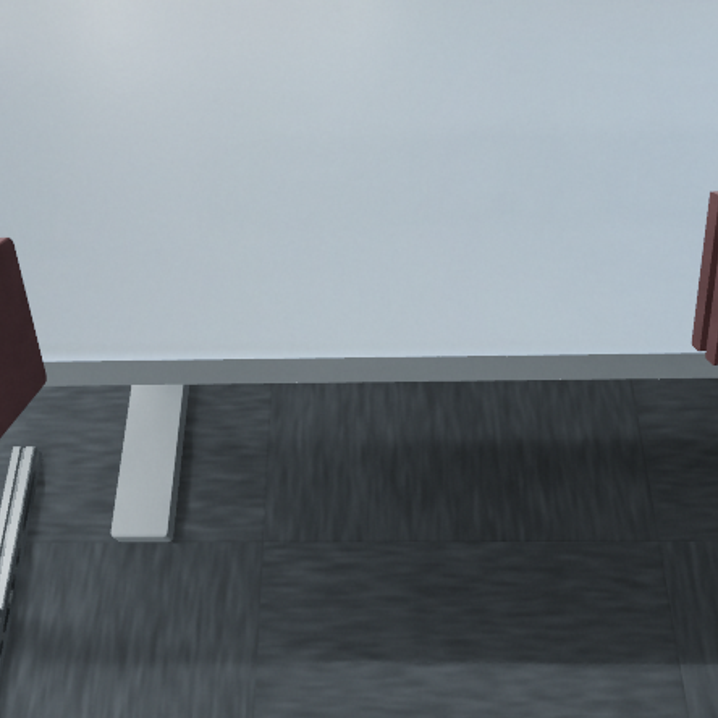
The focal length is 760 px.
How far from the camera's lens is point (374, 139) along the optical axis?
35.1cm

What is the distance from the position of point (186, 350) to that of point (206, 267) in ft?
0.13

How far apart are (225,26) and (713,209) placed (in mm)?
351

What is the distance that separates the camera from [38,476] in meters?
1.02

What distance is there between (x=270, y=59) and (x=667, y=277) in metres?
0.21

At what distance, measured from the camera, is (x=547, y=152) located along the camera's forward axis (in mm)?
346

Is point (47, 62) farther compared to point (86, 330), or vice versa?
point (47, 62)

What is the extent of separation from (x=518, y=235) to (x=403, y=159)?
6.4 cm

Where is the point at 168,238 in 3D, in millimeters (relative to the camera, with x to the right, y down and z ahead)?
(-83, -53, 331)

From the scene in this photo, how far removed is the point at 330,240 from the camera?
32.8cm

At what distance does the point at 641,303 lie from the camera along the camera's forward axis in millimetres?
312

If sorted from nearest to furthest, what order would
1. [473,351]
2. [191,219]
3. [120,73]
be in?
[473,351], [191,219], [120,73]

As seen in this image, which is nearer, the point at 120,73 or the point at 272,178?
the point at 272,178

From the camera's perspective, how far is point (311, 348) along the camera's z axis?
1.006ft

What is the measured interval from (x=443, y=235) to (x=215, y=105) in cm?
13.0

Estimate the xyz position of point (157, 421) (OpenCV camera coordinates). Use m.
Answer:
(-0.269, 0.082, 1.019)

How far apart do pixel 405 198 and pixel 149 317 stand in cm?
12.2

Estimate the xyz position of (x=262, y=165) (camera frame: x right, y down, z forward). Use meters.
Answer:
(-0.044, -0.088, 0.347)

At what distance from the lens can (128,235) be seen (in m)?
0.33

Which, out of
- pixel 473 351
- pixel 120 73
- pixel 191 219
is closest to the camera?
pixel 473 351

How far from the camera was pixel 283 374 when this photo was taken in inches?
12.57

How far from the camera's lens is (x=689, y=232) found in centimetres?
32.6

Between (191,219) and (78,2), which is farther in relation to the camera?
(78,2)
